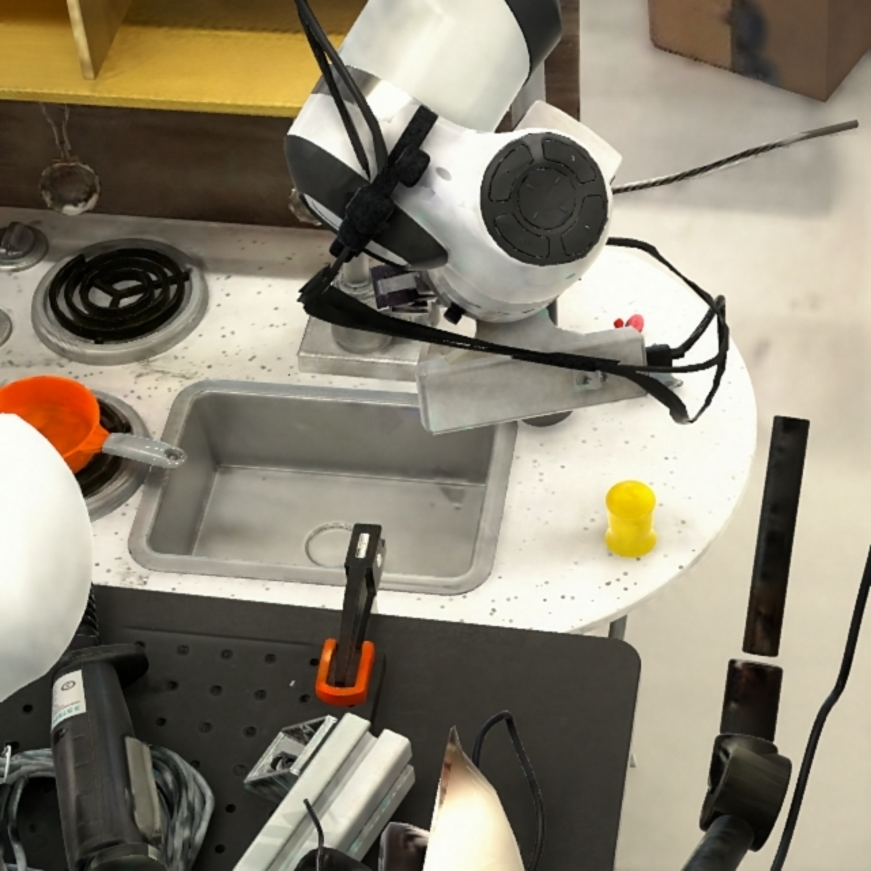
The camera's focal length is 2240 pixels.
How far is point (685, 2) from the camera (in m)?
2.770
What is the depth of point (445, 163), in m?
1.154
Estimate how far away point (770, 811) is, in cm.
101.9
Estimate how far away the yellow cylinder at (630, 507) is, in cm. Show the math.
Actual size ≈ 5.4 cm
Endpoints: (630, 480), (630, 557)
Size in the image = 557 - 480 = 77 px
Depth = focal length * actual size / size in the image = 2240 * 5.4 / 77 = 157.1 cm
